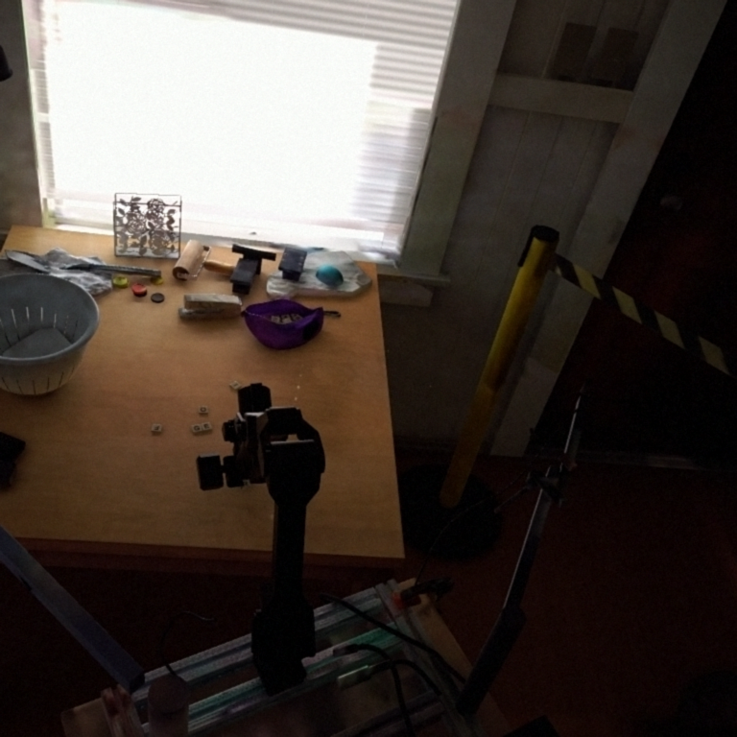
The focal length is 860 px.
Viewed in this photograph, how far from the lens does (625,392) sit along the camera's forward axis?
2712 mm

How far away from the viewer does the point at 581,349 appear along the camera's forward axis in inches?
100.72

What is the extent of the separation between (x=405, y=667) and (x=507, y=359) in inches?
37.05

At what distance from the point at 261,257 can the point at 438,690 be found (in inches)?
44.93

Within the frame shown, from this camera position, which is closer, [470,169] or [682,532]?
[470,169]

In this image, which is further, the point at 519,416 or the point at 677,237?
the point at 519,416

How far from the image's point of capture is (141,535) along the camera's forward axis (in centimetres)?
152.0

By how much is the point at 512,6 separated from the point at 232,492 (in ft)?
3.796

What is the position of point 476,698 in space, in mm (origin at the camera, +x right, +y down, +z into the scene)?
(163, 499, 1307)

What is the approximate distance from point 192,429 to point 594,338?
1.317 metres

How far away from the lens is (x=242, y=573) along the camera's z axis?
1610 mm

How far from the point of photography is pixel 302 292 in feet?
6.794

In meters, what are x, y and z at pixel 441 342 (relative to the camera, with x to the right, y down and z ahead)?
(0.212, -0.076, 2.497)

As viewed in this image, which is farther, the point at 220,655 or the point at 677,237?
the point at 677,237

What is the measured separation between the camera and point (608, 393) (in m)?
2.711

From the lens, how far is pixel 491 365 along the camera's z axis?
7.169ft

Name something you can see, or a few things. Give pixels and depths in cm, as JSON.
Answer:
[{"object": "metal rose napkin holder", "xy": [169, 253], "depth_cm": 208.3}, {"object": "purple bag", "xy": [280, 335], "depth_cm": 191.7}, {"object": "irregular grey-white slab", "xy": [312, 286], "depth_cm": 207.3}, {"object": "colander", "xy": [11, 297], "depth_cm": 173.1}]

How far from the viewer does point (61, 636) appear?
2138 mm
